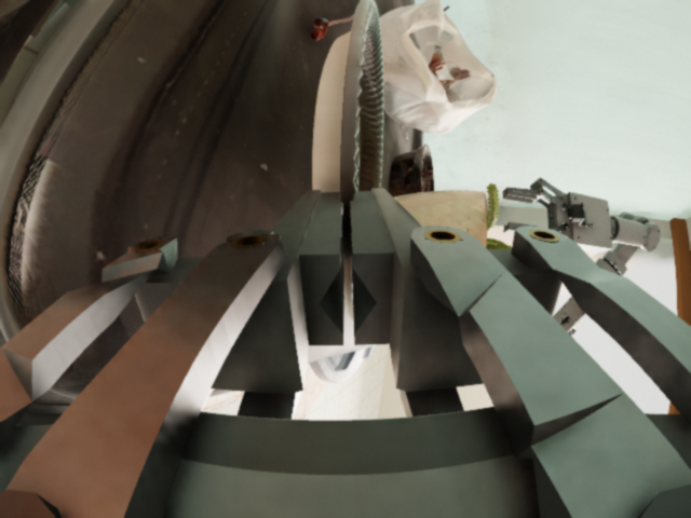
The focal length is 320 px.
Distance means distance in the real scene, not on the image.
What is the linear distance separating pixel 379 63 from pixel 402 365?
8.08 inches

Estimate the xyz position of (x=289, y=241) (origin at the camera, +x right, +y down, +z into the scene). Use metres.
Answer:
(-0.011, -0.004, 0.062)

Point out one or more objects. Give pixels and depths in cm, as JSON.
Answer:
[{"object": "round soil container", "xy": [394, 183], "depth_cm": 47.7}, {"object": "white plastic bag", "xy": [423, 110], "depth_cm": 40.4}]

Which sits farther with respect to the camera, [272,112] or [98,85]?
[272,112]

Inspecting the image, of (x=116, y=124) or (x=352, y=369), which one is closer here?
(x=116, y=124)

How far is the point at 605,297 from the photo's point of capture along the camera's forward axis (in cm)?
2.9

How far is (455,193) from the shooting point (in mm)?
322

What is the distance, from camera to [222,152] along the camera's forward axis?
0.442 feet

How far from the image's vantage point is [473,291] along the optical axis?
0.034 m

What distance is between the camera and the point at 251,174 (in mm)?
164

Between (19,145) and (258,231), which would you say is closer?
(258,231)

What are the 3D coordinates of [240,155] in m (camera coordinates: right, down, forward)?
(-0.054, -0.052, 0.150)

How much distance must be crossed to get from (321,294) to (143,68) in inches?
4.29

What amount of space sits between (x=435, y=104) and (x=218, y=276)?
429 mm

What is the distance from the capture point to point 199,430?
0.021 meters

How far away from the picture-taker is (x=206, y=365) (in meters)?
0.025

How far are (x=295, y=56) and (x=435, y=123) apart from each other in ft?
0.956

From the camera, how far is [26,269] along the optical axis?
0.069m
